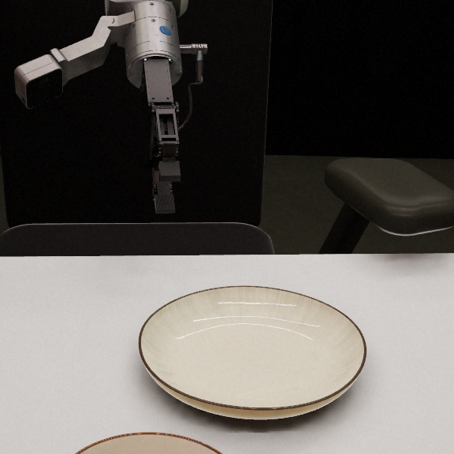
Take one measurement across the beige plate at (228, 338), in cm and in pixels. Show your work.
Real span ≈ 18.0 cm
Edges: (139, 352), (366, 352)
Apparent span = 366 - 139 = 227 px
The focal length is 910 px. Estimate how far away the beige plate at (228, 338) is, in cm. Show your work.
Distance from the camera = focal length × real span / apparent span = 910 × 18.0 / 227 = 72.2 cm
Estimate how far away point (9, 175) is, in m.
1.44
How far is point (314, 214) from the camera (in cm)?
243.7
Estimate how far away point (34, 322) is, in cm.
79.5
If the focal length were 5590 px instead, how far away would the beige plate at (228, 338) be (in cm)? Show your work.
Distance from the camera = focal length × real span / apparent span = 5590 × 18.0 / 227 = 443.3 cm
